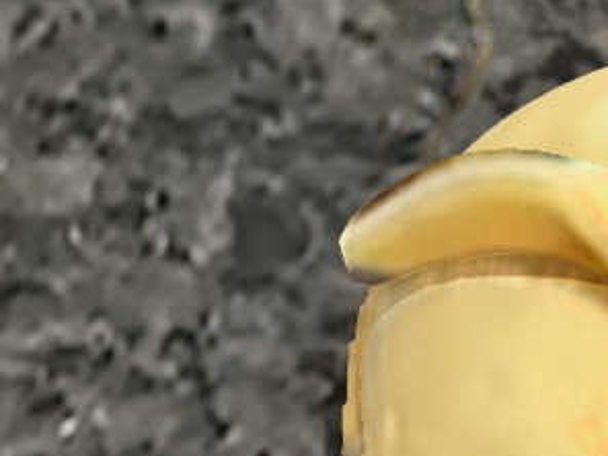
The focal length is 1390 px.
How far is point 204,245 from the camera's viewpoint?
0.273m

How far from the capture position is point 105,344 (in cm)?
26.5

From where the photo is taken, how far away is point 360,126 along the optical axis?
283 millimetres

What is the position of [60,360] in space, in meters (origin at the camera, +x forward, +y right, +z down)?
(0.264, -0.046, 0.025)

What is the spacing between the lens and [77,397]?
0.260m

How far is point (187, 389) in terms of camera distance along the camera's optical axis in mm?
259

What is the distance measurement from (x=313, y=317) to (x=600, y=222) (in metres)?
0.104

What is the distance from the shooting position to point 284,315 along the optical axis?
26.5 cm

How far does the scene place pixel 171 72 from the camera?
0.958 ft

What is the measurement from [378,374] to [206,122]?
0.329ft

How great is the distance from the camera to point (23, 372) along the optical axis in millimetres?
263

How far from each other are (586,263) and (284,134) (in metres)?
0.123

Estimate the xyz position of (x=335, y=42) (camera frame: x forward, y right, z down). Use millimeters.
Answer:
(293, 7, -39)

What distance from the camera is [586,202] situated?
16.8 cm

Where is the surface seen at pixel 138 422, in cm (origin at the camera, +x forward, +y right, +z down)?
(25.7, -3.1, 3.6)
